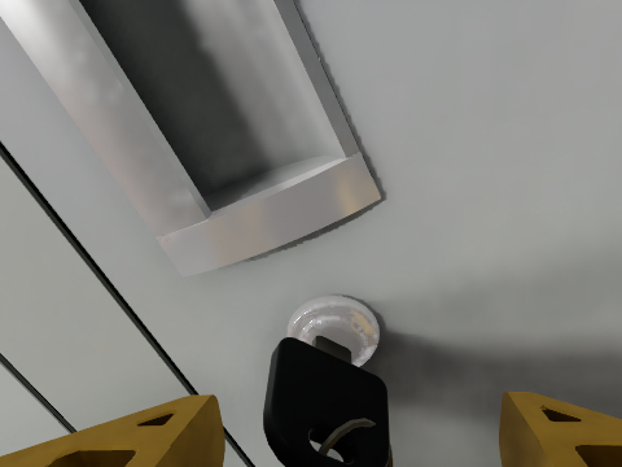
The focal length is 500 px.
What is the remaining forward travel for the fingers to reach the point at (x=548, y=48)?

Roughly 0.5in ahead of the tips.

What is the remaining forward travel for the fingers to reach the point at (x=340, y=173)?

Roughly 0.4in ahead of the tips.

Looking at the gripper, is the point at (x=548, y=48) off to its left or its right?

right

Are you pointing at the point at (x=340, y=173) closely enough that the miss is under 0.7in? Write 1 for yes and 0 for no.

0

